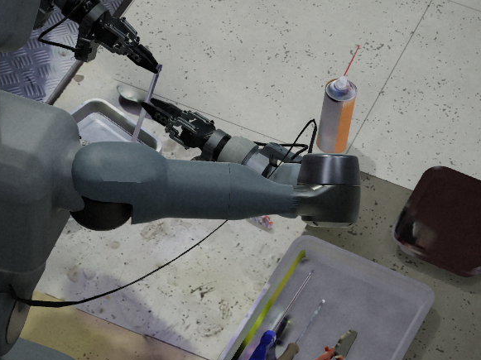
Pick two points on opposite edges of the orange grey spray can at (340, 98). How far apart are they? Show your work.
True size ≈ 6.5 cm
Edge pixels: (323, 96), (355, 101)
Size in the image = √((355 - 323)² + (101 - 96)²) = 32 px
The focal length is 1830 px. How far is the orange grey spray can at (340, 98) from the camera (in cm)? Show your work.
Depth = focal length · true size / size in the image = 1830 · 6.5 / 32 = 371.7 cm
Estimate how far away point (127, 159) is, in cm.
271.5
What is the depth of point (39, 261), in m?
2.799
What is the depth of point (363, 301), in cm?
358.5
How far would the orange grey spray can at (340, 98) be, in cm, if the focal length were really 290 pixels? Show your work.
Depth = focal length · true size / size in the image = 290 · 6.5 / 32 = 58.9 cm
